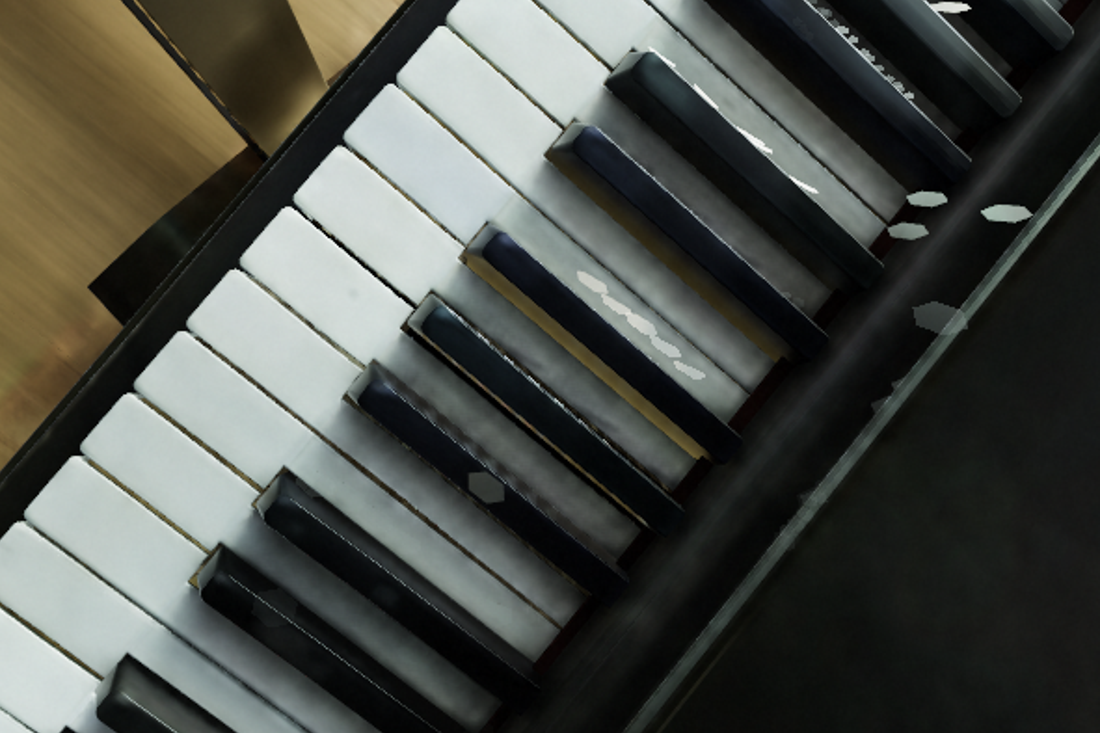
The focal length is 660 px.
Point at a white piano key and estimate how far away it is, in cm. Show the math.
Position in the image: (311, 265)
Edge pixels: (260, 232), (633, 539)
Size in pixels = sqrt((633 - 260)^2 + (539 - 232)^2) = 483 px
Physical size ≈ 14.6 cm
Depth = focal length * physical size / size in pixels = 660 * 14.6 / 483 = 20.0 cm
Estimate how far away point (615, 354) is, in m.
0.19
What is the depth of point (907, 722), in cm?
11.1
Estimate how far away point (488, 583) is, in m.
0.20
